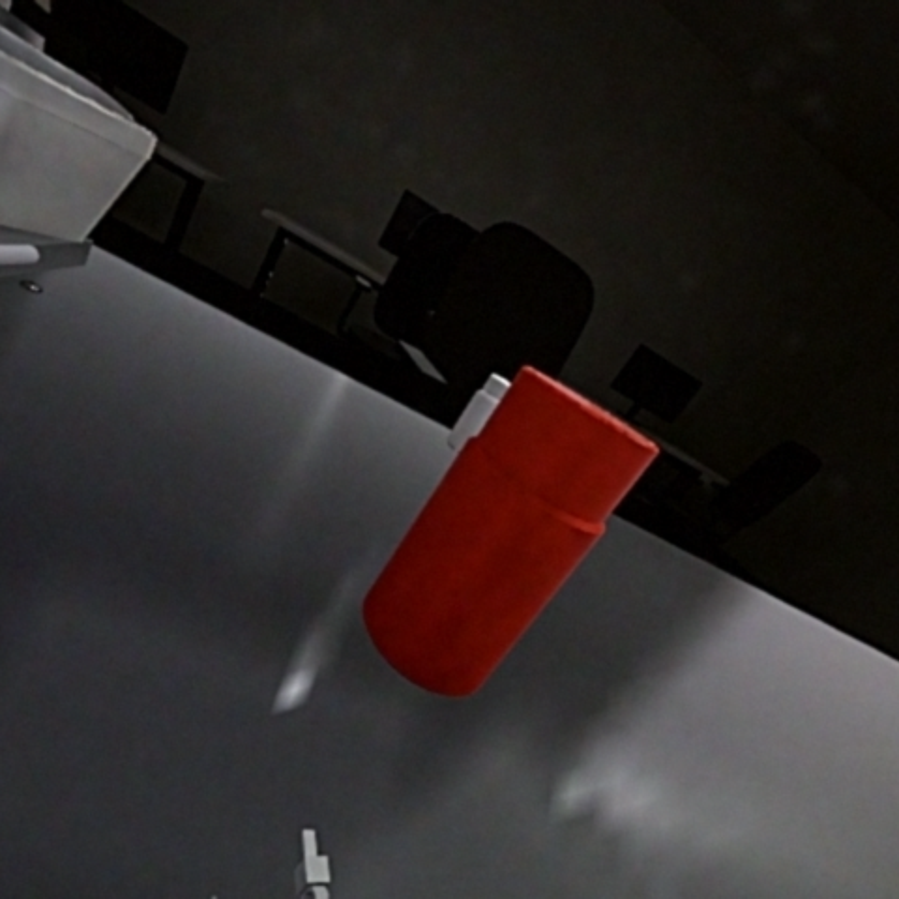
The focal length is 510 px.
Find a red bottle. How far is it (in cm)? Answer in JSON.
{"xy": [542, 435], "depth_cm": 14.8}
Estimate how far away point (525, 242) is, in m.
1.44
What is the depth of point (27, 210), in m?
0.30
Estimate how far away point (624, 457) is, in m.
0.14
